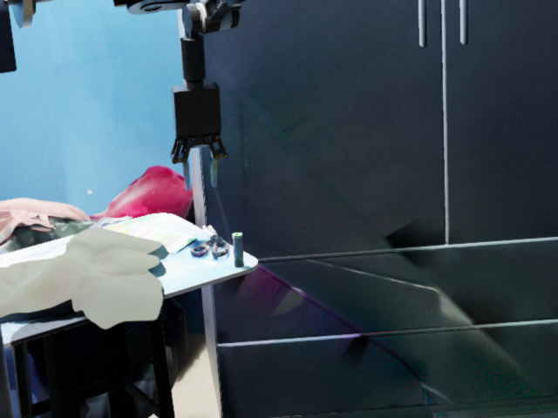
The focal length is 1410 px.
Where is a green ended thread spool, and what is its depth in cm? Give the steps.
Position in the image: (236, 252)
Edge pixels: (237, 232), (239, 268)
Apparent size = √((239 - 237)² + (268 - 232)²) = 36 px
Actual size ≈ 7.3 cm
Depth = focal length × actual size / apparent size = 1410 × 7.3 / 36 = 285.9 cm
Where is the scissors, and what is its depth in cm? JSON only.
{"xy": [215, 239], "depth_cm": 295.9}
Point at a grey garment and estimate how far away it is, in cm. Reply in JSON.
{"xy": [91, 279], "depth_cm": 266.9}
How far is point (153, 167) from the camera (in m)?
3.673
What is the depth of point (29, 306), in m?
2.631
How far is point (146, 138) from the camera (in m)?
3.651
